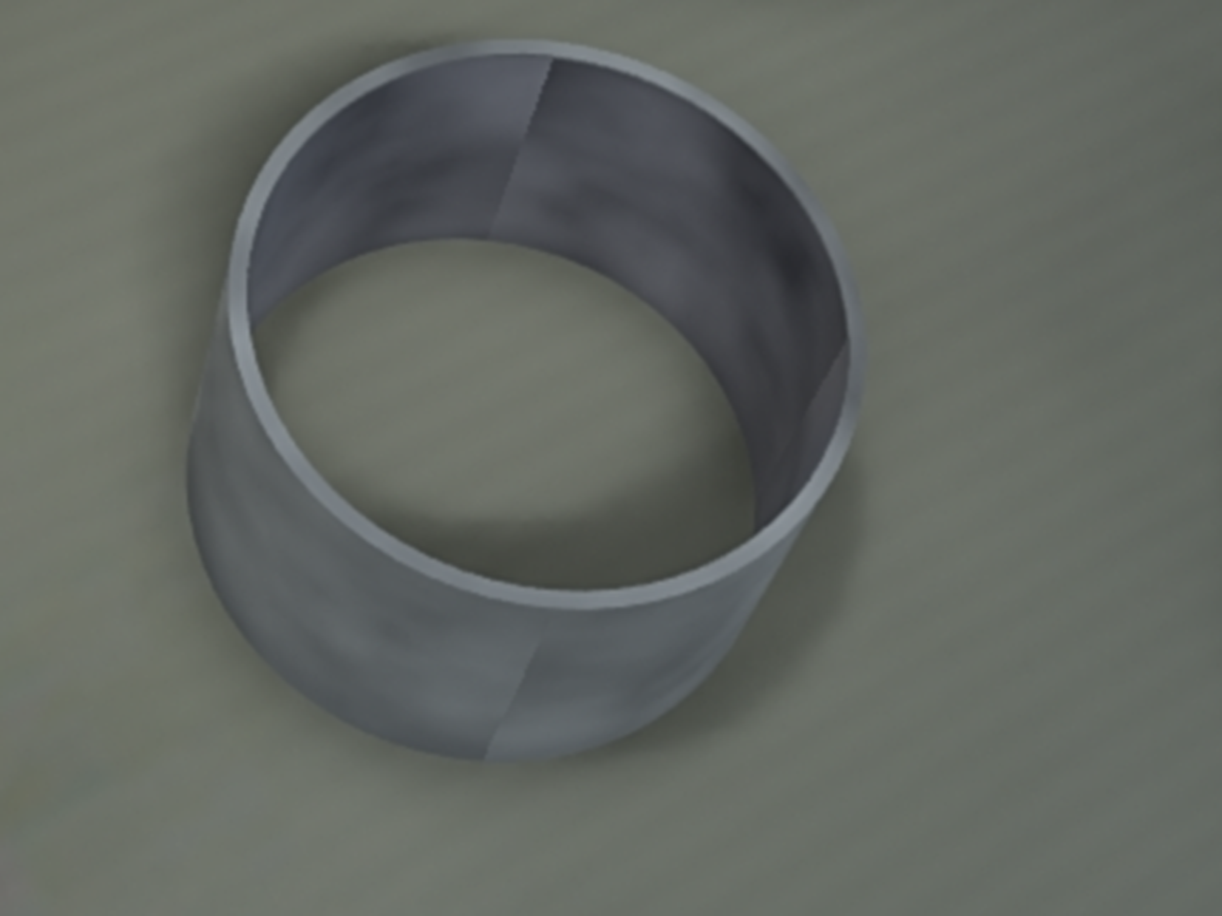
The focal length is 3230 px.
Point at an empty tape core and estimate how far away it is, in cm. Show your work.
Position in the image: (724, 256)
Edge pixels: (439, 755), (614, 54)
Apparent size = √((614 − 439)² + (755 − 54)²) = 723 px
Real size ≈ 9.3 cm
Depth = focal length × real size ÷ apparent size = 3230 × 9.3 ÷ 723 = 41.5 cm
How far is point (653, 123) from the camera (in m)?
0.43
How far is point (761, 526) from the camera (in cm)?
44.1
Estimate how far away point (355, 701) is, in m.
0.41
